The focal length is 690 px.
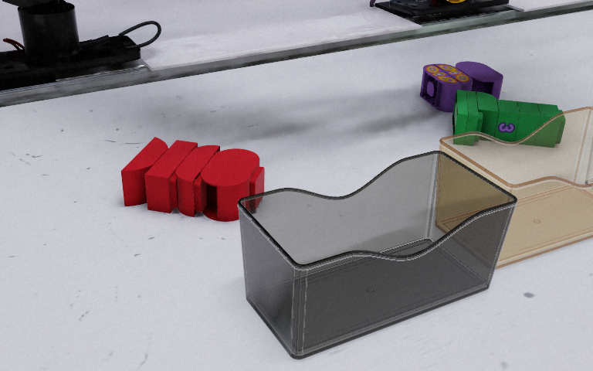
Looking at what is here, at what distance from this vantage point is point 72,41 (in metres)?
0.773

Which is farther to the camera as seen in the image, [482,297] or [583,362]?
[482,297]

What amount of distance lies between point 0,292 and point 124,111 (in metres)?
0.298

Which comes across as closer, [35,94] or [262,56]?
[35,94]

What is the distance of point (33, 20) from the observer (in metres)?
0.742

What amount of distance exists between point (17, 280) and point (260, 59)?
1.670 ft

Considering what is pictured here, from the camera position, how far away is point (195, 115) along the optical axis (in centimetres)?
70.1

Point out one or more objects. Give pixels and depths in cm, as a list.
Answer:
- long red toy brick (167,167): 53.2 cm
- dark grey clear container (448,225): 48.8 cm

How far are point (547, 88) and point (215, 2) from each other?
1.725 ft

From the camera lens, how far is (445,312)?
1.445 ft

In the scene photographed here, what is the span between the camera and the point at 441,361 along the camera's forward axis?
40.2cm

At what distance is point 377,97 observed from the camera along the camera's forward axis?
75.9cm

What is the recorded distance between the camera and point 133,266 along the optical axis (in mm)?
473

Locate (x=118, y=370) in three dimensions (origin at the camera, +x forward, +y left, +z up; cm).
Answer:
(38.7, 10.0, -10.4)

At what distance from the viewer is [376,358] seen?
0.402 metres

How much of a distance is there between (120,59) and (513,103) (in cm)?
44.3

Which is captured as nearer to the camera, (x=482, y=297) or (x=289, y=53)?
(x=482, y=297)

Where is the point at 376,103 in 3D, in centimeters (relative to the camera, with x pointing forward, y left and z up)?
(74.4, -8.7, 8.8)
